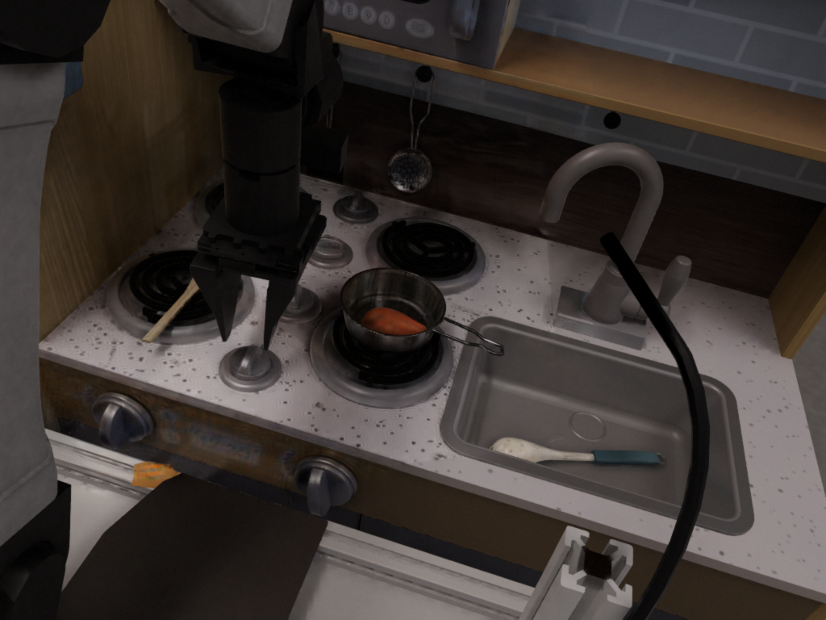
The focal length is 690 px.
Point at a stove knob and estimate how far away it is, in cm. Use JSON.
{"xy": [252, 358], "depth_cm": 59.3}
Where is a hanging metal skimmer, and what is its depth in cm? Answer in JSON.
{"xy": [426, 175], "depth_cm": 81.7}
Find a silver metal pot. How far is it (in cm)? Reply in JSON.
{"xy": [426, 297], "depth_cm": 66.9}
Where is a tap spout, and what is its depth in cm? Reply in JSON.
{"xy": [641, 215], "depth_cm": 63.6}
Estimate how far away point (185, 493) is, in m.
0.47
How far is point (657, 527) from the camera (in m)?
0.55
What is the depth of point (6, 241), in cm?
25.2
